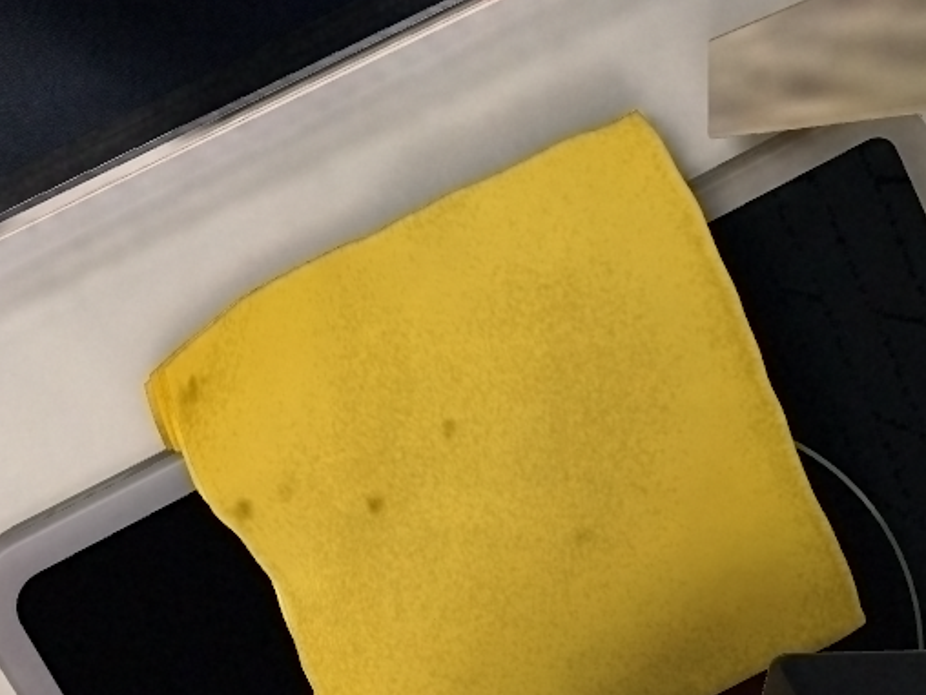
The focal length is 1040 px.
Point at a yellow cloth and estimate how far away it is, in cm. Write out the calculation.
Location: (520, 493)
Edges: (270, 579), (763, 363)
Size in pixels = √((763 − 270)² + (579 − 363)²) = 538 px
Actual size ≈ 9.5 cm
Distance from the camera = focal length × actual size ÷ size in pixels = 1040 × 9.5 ÷ 538 = 18.4 cm
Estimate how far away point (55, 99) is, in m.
0.68
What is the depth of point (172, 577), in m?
0.19
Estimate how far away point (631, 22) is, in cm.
18.8
